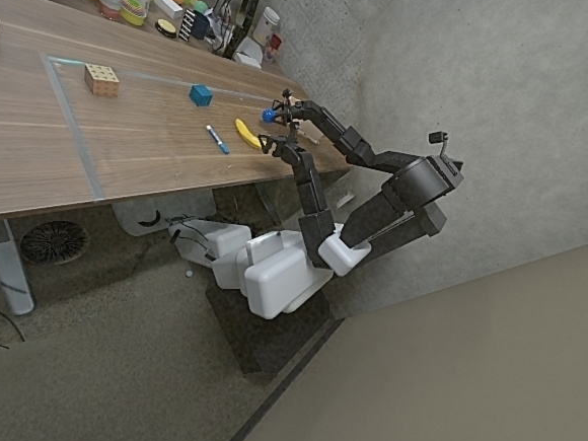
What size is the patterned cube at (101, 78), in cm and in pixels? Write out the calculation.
Actual span ≈ 8.1 cm
Edges: (99, 96), (103, 67)
Span in the image = √((103 - 99)² + (96 - 67)²) = 29 px
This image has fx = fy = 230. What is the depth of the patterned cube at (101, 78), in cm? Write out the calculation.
Distance = focal length × actual span / span in the image = 230 × 8.1 / 29 = 64.2 cm
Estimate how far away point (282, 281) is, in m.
0.72
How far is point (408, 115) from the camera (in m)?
1.28
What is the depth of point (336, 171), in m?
1.62
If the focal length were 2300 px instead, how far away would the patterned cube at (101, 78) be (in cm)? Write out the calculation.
Distance = focal length × actual span / span in the image = 2300 × 8.1 / 29 = 642.4 cm
